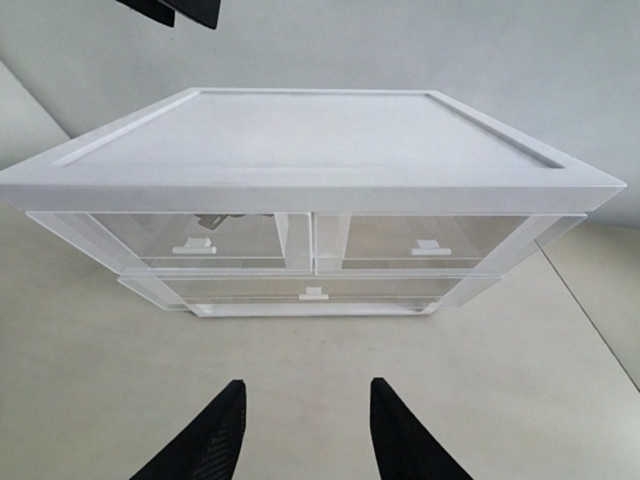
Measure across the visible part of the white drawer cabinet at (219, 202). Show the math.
Real span ~ 34.3 cm
Edges: (5, 202), (604, 202)
Apparent span = 604 - 5 = 599 px
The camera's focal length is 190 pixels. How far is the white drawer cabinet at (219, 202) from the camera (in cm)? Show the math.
Depth = focal length * real span / apparent span = 190 * 34.3 / 599 = 10.9 cm
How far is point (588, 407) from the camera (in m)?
0.220
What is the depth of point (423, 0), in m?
0.278
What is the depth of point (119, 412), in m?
0.213
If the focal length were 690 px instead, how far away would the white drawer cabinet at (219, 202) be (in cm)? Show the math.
Depth = focal length * real span / apparent span = 690 * 34.3 / 599 = 39.5 cm
